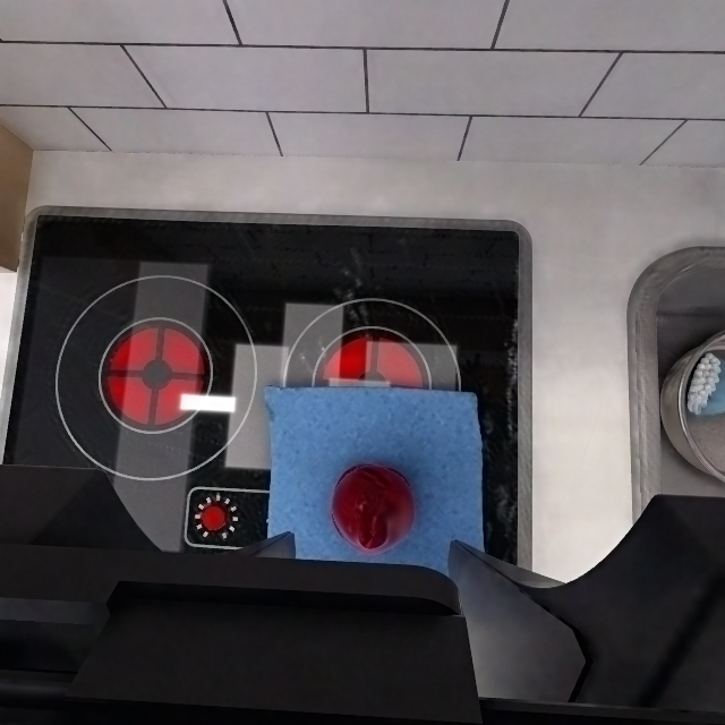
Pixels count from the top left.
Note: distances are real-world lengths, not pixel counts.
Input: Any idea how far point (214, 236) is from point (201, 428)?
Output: Point (201, 428) lies at a distance from point (214, 236) of about 4 inches.
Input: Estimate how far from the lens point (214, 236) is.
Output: From where the picture was taken, point (214, 236) is about 9 inches away.
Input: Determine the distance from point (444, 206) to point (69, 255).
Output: The distance of point (444, 206) from point (69, 255) is about 8 inches.
